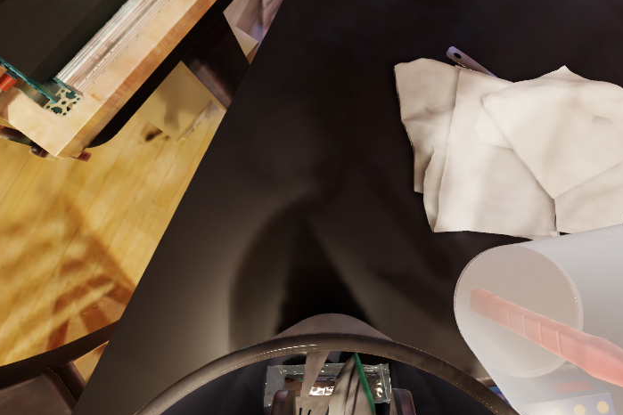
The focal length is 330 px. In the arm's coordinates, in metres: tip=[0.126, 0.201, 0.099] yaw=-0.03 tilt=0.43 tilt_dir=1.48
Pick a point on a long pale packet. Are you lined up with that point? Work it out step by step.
Long pale packet: at (349, 388)
Where the gripper would land: (340, 350)
Gap right in the image ≈ 0.013 m
Gap up in the image ≈ -0.099 m
Image right, in the arm's axes = (cos(yaw), sin(yaw)) = (cos(-0.03), sin(-0.03)) = (1.000, -0.030)
Image up, in the arm's axes = (-sin(yaw), cos(yaw)) = (0.030, 1.000)
Move = gap right * image right + gap up * image up = 0.013 * (1.000, -0.030) + (-0.099) * (0.030, 1.000) = (0.010, -0.099) m
Target = tip + move = (0.126, 0.201) + (0.010, -0.099) = (0.136, 0.102) m
Length of the move = sqrt(0.010^2 + (-0.099)^2) = 0.100 m
Lined up (within 0.02 m)? 0.100 >= 0.02, so no
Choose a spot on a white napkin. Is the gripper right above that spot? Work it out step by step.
White napkin: at (542, 131)
Where the gripper would land: (340, 350)
Gap right in the image ≈ 0.276 m
Gap up in the image ≈ 0.186 m
Image right, in the arm's axes = (cos(yaw), sin(yaw)) = (cos(-0.03), sin(-0.03)) = (1.000, -0.030)
Image up, in the arm's axes = (-sin(yaw), cos(yaw)) = (0.030, 1.000)
Move = gap right * image right + gap up * image up = 0.276 * (1.000, -0.030) + 0.186 * (0.030, 1.000) = (0.282, 0.178) m
Target = tip + move = (0.126, 0.201) + (0.282, 0.178) = (0.408, 0.379) m
Length of the move = sqrt(0.282^2 + 0.178^2) = 0.333 m
Lined up (within 0.02 m)? 0.333 >= 0.02, so no
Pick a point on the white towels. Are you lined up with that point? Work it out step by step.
White towels: at (498, 178)
Where the gripper would land: (340, 350)
Gap right in the image ≈ 0.222 m
Gap up in the image ≈ 0.126 m
Image right, in the arm's axes = (cos(yaw), sin(yaw)) = (cos(-0.03), sin(-0.03)) = (1.000, -0.030)
Image up, in the arm's axes = (-sin(yaw), cos(yaw)) = (0.030, 1.000)
Move = gap right * image right + gap up * image up = 0.222 * (1.000, -0.030) + 0.126 * (0.030, 1.000) = (0.226, 0.119) m
Target = tip + move = (0.126, 0.201) + (0.226, 0.119) = (0.352, 0.320) m
Length of the move = sqrt(0.226^2 + 0.119^2) = 0.255 m
Lined up (within 0.02 m)? 0.255 >= 0.02, so no
